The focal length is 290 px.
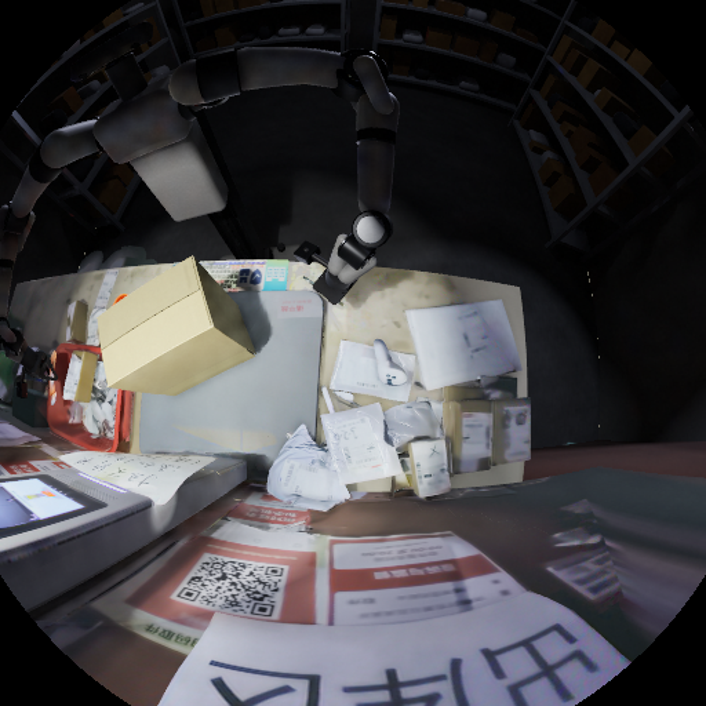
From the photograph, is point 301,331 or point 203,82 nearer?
point 203,82

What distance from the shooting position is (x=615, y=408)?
1302mm

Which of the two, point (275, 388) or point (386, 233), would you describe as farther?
point (275, 388)

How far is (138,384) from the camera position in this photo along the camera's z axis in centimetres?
46.1

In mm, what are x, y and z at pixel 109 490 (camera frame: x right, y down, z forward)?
(-298, 168, 233)

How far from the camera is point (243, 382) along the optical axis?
0.661 m

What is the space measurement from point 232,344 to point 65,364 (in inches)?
28.94

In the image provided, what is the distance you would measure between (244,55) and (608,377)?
2317 mm

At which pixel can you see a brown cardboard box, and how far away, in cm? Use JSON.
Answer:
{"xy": [141, 352], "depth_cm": 41.2}

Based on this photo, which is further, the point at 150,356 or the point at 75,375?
the point at 75,375

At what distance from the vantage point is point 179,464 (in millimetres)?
366

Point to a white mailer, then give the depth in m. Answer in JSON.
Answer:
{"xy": [461, 341], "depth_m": 0.720}

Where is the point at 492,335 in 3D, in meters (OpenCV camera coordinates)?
(0.384, -0.047, 0.724)

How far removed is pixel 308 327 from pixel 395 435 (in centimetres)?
32.9

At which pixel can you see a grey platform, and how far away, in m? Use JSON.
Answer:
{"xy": [287, 371], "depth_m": 0.671}

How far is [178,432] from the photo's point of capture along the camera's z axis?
0.628 meters

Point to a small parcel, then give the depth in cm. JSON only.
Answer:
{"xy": [86, 360], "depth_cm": 55.7}

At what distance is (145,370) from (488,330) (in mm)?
813

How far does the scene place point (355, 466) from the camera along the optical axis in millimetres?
580

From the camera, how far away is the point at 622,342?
130.2cm

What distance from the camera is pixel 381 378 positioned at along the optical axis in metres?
0.666

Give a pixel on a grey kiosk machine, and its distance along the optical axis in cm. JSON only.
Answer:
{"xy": [130, 491], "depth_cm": 25.2}

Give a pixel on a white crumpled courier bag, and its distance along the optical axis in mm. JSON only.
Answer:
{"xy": [294, 476], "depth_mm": 569}
